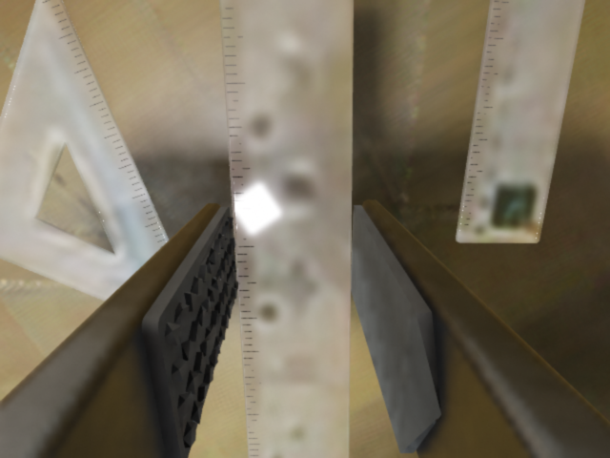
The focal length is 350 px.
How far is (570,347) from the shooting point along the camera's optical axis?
0.437 ft

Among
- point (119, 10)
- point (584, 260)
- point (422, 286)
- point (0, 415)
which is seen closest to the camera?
point (0, 415)

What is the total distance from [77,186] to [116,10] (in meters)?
0.056

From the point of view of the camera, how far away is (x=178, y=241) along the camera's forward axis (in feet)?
0.207

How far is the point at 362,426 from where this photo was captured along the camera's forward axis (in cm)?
13.7

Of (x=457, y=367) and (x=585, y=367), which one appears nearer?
(x=457, y=367)

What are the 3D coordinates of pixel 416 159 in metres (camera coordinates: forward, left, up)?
(0.117, -0.037, 0.023)

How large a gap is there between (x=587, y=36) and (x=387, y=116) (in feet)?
0.220

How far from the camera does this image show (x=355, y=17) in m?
0.107

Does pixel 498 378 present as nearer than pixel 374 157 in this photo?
Yes

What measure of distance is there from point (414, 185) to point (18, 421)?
0.113 meters

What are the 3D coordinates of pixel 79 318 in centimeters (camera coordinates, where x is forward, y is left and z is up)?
(12.4, 8.0, -3.2)

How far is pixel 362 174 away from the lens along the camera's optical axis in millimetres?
117

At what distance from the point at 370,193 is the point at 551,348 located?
93mm

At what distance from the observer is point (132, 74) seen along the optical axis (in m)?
0.109

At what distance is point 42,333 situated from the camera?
0.411ft

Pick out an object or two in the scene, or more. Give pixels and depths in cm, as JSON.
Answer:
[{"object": "clear straight ruler", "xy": [518, 135], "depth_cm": 11.4}]

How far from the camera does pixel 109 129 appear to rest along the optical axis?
109 millimetres
